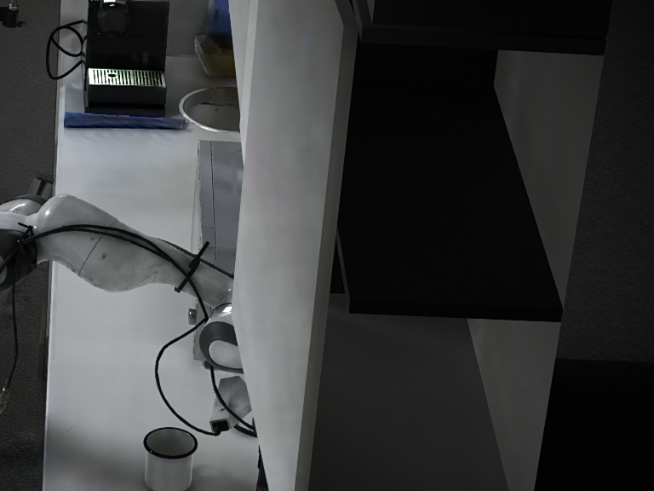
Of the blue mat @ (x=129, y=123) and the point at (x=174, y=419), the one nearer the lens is the point at (x=174, y=419).
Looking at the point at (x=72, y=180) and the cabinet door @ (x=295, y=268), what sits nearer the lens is the cabinet door @ (x=295, y=268).
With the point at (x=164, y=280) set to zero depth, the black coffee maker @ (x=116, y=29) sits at one hundred thirty-eight centimetres.
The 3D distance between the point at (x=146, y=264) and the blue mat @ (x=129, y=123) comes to one hundred fifty-one centimetres.
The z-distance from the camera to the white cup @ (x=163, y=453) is four hundred thirty-one centimetres.
